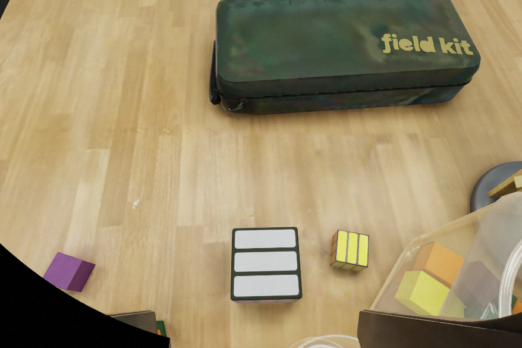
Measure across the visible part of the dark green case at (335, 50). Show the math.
Real size ~ 28.7 cm
Opposite edges: (212, 57), (474, 44)
Size in the image = sqrt((474 - 212)**2 + (57 - 44)**2) = 262 px
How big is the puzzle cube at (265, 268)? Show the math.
Real size ~ 5.8 cm
Opposite edges: (264, 227), (266, 302)
Size in the image = sqrt((266 - 264)**2 + (302 - 227)**2) = 75 px
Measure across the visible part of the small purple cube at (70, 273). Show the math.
Real size ~ 3.5 cm
Opposite edges: (49, 266), (87, 279)
Size in the image = sqrt((87 - 49)**2 + (279 - 266)**2) = 40 px
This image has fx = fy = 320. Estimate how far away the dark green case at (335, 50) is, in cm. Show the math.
Distance = focal length * real size / size in the image = 320 * 28.7 / 262 = 35.1 cm
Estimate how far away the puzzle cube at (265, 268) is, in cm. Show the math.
Distance = focal length * real size / size in the image = 320 * 5.8 / 75 = 24.7 cm
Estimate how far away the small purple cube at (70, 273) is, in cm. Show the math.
Distance = focal length * real size / size in the image = 320 * 3.5 / 40 = 28.0 cm
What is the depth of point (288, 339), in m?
0.275
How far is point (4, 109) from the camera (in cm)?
38.9
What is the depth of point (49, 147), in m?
0.364
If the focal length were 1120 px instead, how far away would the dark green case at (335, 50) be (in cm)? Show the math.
Distance = focal length * real size / size in the image = 1120 * 28.7 / 262 = 122.7 cm
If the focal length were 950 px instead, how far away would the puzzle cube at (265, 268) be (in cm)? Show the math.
Distance = focal length * real size / size in the image = 950 * 5.8 / 75 = 73.5 cm
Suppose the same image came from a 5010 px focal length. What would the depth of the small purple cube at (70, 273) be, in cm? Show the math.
Distance = focal length * real size / size in the image = 5010 * 3.5 / 40 = 438.4 cm
